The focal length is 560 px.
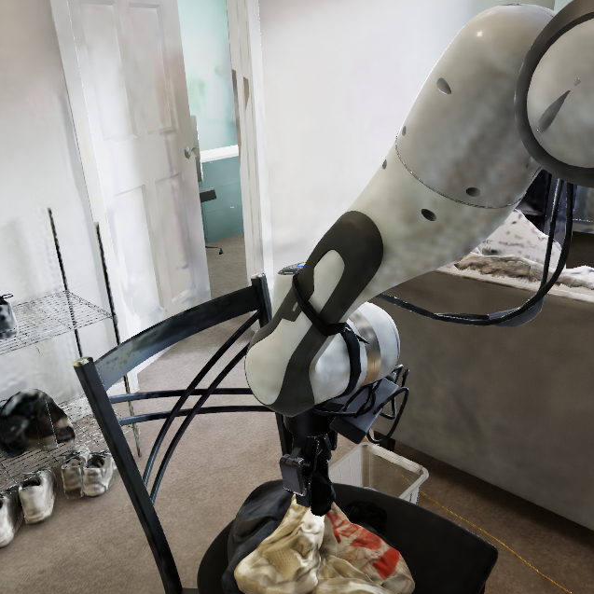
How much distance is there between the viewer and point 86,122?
2.074 metres

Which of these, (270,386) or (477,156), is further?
(270,386)

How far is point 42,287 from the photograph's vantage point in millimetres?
2086

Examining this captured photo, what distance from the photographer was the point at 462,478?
1899 mm

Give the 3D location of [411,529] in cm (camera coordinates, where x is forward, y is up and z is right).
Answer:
(106.1, -44.3, 21.5)

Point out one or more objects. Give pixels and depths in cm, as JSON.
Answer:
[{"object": "black chair", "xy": [449, 566], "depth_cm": 98.0}, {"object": "tennis shoe", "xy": [34, 512], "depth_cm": 169.5}, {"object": "beige cloth", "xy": [338, 586], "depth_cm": 82.6}]

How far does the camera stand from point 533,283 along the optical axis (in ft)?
4.583

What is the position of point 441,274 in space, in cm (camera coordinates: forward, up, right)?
(146.2, 5.1, 35.6)

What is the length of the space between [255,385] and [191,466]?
152.3cm

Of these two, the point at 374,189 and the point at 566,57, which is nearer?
the point at 566,57

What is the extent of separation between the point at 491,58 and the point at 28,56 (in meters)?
1.948

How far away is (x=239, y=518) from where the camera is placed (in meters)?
0.993

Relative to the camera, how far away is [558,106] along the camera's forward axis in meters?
0.308

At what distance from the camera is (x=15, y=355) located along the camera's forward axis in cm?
206.3

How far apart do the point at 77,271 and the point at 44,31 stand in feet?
2.775

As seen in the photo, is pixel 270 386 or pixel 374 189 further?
pixel 270 386

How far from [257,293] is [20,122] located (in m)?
1.311

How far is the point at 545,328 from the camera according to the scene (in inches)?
52.75
